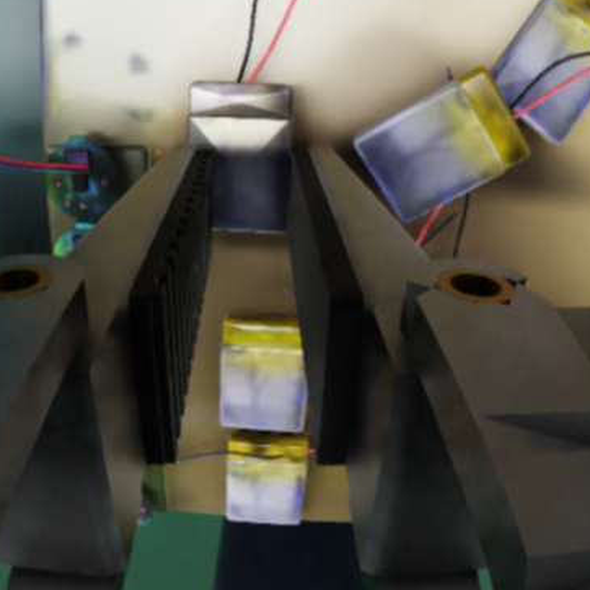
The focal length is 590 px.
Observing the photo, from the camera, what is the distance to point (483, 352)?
34 millimetres

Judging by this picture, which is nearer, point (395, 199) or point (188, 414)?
point (395, 199)

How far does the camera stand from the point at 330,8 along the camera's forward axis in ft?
0.332

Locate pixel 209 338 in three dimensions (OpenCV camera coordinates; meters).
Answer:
(-0.019, 0.010, 0.132)

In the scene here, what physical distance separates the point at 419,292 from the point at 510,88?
0.078 m

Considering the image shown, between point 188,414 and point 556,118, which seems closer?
point 556,118

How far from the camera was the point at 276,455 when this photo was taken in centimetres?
14.1

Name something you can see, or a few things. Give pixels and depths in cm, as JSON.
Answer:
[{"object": "battery", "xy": [256, 199], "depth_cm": 11.2}]

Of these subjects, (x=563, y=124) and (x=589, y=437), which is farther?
(x=563, y=124)

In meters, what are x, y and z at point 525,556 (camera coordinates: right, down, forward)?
(0.009, 0.010, 0.020)

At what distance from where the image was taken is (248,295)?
0.419ft

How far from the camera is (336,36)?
10.4cm

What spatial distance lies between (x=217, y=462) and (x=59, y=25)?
0.111 metres

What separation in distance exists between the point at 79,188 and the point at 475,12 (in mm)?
84

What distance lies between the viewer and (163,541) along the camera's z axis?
1.297m

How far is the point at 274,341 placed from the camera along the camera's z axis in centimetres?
12.7

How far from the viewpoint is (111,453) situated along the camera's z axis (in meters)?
0.044
